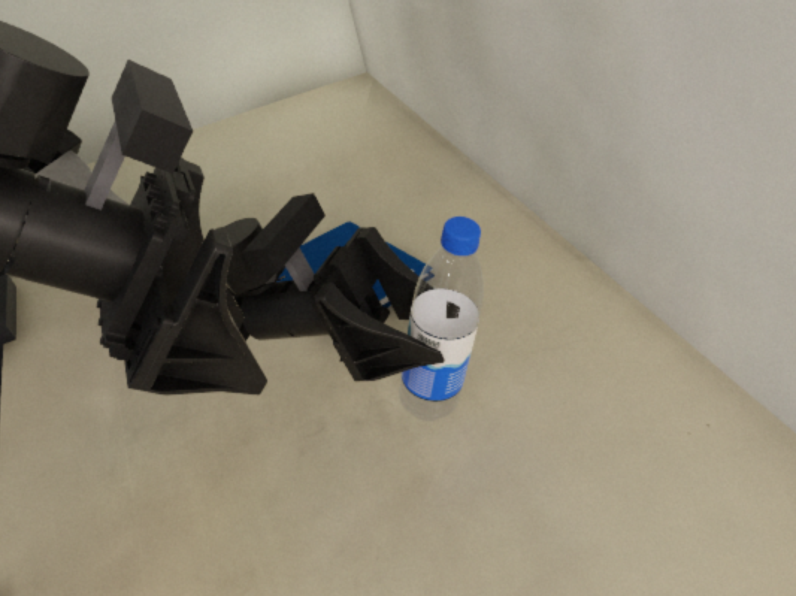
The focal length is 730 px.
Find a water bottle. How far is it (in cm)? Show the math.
Pixel: (438, 298)
Edges: (408, 326), (473, 341)
Size in the image = √((473 − 408)² + (341 − 326)²) = 67 px
Physical size ≈ 6.0 cm
Depth = focal length × physical size / size in the image = 730 × 6.0 / 67 = 65.4 cm
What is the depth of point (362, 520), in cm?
65.8
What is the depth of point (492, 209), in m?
1.028
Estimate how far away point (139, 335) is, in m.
0.427
